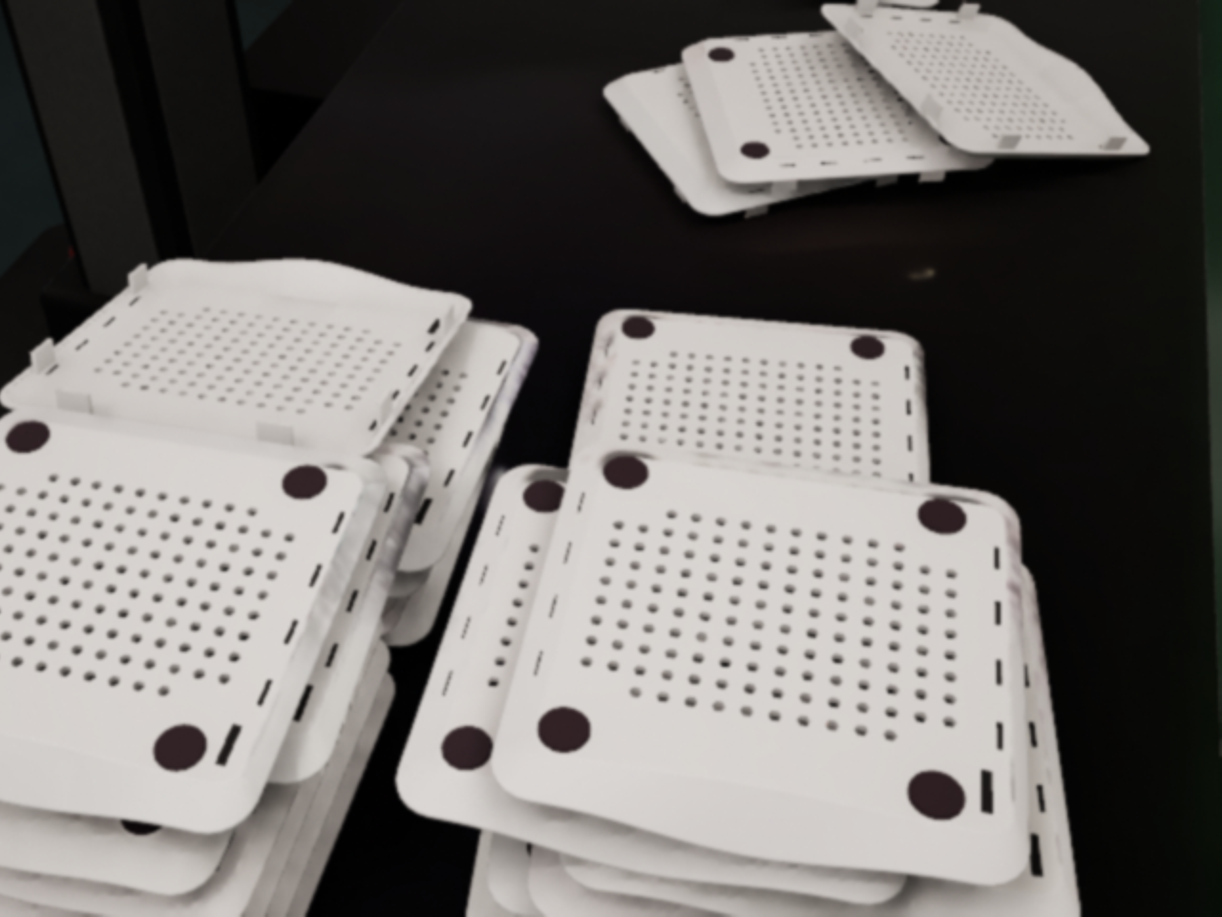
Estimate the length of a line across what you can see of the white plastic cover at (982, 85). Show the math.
Actual size ≈ 11.3 cm
Edges: (854, 5), (1098, 158)
Size in the image = √((1098 − 854)² + (158 − 5)²) = 288 px
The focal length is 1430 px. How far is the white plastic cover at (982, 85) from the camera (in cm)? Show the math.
Distance from the camera = focal length × actual size ÷ size in the image = 1430 × 11.3 ÷ 288 = 56.1 cm
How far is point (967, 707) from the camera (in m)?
0.28
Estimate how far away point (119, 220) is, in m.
1.03
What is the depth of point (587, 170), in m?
0.56
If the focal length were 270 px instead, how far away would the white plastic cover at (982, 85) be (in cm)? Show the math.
Distance from the camera = focal length × actual size ÷ size in the image = 270 × 11.3 ÷ 288 = 10.6 cm
